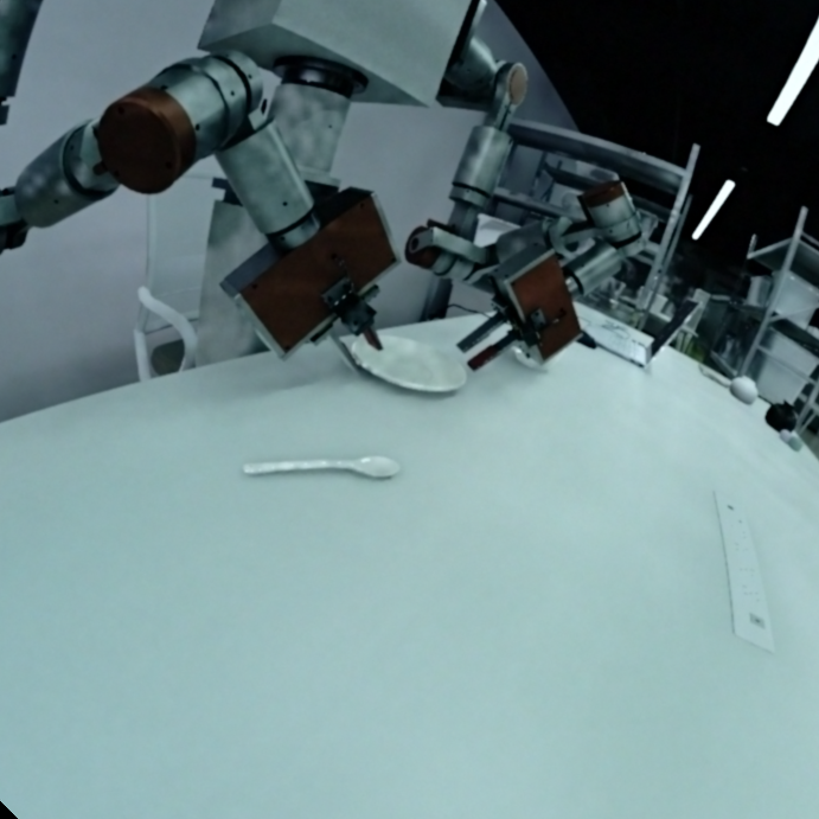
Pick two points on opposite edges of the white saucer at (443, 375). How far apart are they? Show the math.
Actual size: about 14.6 cm
Edges: (353, 344), (464, 381)
Apparent size = sqrt((464 - 353)^2 + (381 - 344)^2) = 117 px
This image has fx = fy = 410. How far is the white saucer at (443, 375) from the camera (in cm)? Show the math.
Distance from the camera = focal length * actual size / apparent size = 410 * 14.6 / 117 = 51.2 cm
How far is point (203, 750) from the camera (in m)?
0.107
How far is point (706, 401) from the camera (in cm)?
100.6
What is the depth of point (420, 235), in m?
0.677
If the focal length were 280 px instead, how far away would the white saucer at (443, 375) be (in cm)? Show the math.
Distance from the camera = focal length * actual size / apparent size = 280 * 14.6 / 117 = 34.9 cm
